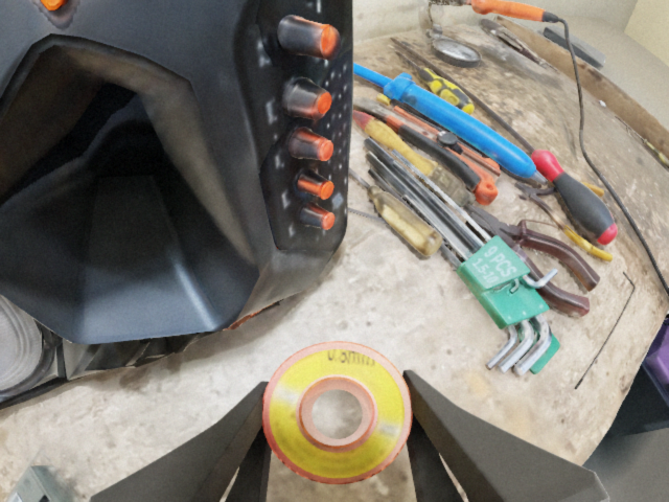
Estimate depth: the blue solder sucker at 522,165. 264 mm.
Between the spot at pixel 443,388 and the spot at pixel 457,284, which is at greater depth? The spot at pixel 457,284 is further away.
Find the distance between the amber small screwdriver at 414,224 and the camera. 232 mm or so.
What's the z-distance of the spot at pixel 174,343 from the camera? It's about 154 mm away.
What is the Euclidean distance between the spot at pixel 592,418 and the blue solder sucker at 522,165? Approximately 228 mm.
